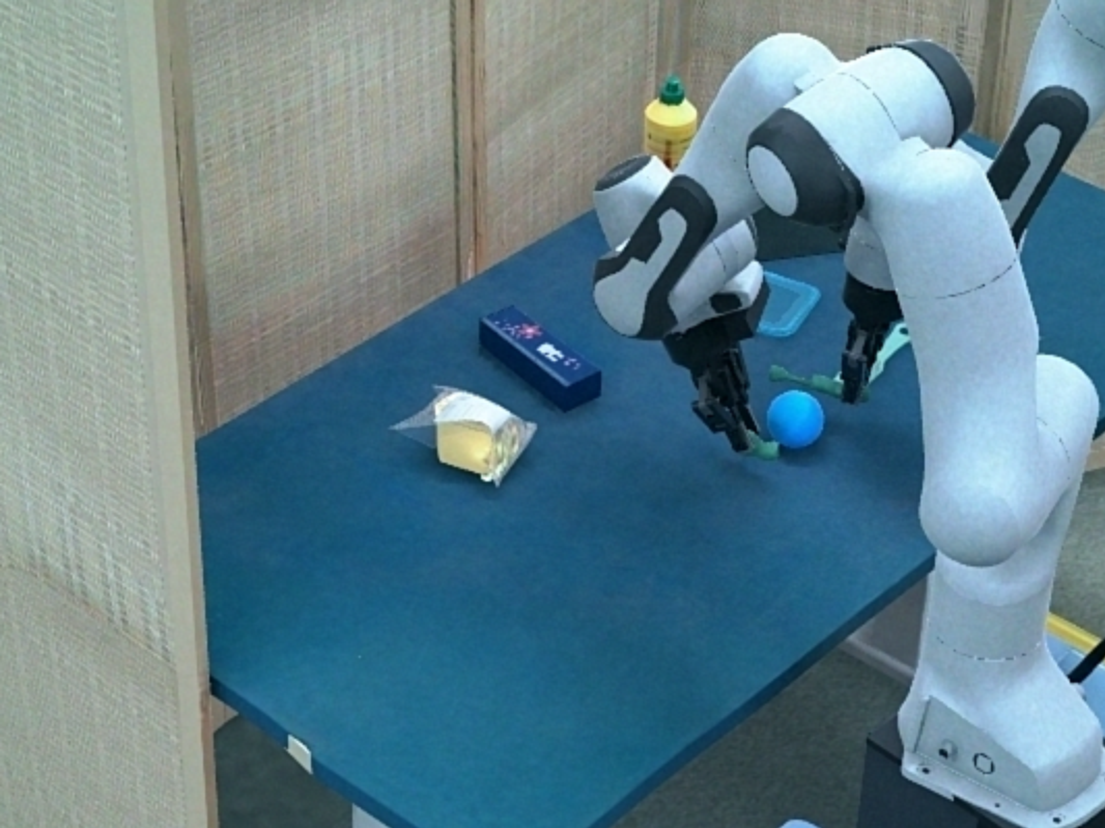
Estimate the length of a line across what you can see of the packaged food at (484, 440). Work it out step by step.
Actual size: about 11.4 cm
Edges: (423, 409), (518, 457)
Size in pixels = sqrt((518 - 423)^2 + (457 - 409)^2) = 106 px
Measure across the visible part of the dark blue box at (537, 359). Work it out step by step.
Actual size: about 6.3 cm
Edges: (522, 379), (557, 336)
Size in pixels = sqrt((557 - 522)^2 + (379 - 336)^2) = 55 px
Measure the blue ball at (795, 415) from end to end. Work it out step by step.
Actual size: about 6.3 cm
Edges: (795, 390), (795, 447)
Size in pixels = 447 - 390 = 57 px
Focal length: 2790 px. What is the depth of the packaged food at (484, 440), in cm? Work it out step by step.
Depth = focal length * actual size / size in pixels = 2790 * 11.4 / 106 = 300.1 cm
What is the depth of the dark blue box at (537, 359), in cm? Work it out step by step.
Depth = focal length * actual size / size in pixels = 2790 * 6.3 / 55 = 319.6 cm
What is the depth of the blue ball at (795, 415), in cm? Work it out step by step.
Depth = focal length * actual size / size in pixels = 2790 * 6.3 / 57 = 308.4 cm
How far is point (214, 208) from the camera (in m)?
3.310
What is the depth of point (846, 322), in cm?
327.2
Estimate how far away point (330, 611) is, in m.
2.809
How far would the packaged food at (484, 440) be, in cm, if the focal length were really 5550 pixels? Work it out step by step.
Depth = focal length * actual size / size in pixels = 5550 * 11.4 / 106 = 596.9 cm
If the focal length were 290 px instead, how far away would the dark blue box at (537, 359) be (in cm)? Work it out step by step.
Depth = focal length * actual size / size in pixels = 290 * 6.3 / 55 = 33.2 cm
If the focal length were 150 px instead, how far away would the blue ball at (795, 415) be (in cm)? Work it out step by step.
Depth = focal length * actual size / size in pixels = 150 * 6.3 / 57 = 16.6 cm
